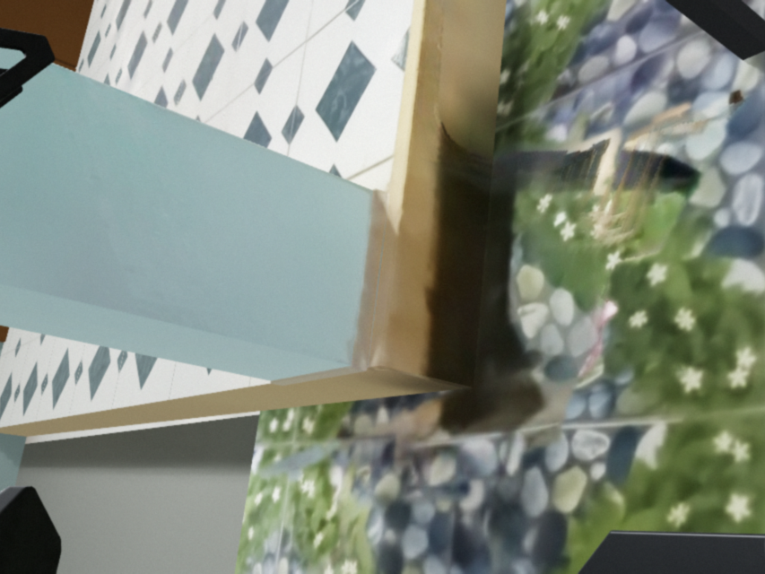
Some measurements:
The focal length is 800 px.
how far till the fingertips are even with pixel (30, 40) roughly 0.371 m
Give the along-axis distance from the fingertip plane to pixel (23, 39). roughly 0.369 m
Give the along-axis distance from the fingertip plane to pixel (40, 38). roughly 0.376 m
